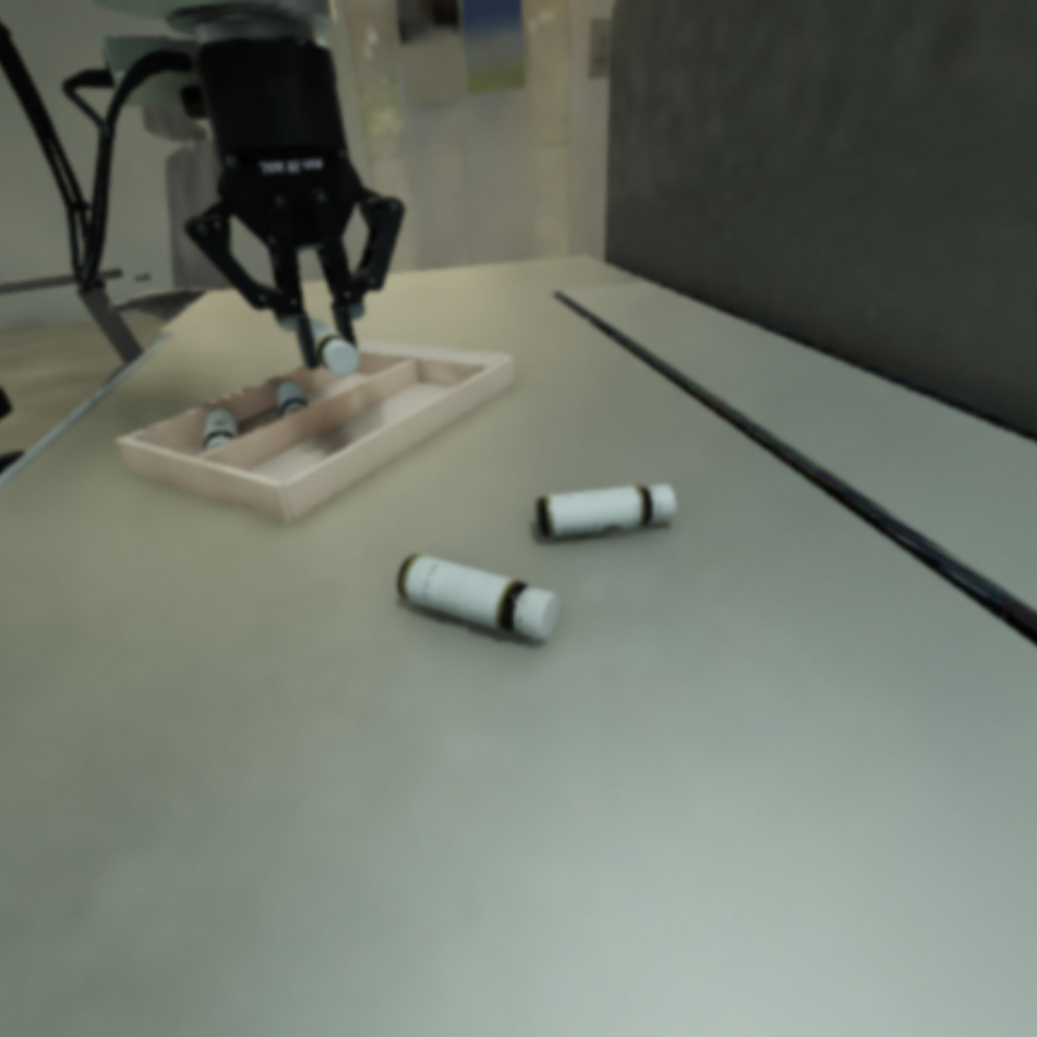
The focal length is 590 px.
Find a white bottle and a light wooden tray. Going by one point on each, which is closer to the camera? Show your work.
White bottle: at (488, 598), depth ≈ 26.7 cm
Light wooden tray: at (361, 406), depth ≈ 52.9 cm
Comparison: 26.7 < 52.9
Closer: white bottle
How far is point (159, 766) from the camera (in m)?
0.226
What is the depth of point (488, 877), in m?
0.184
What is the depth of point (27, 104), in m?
0.364
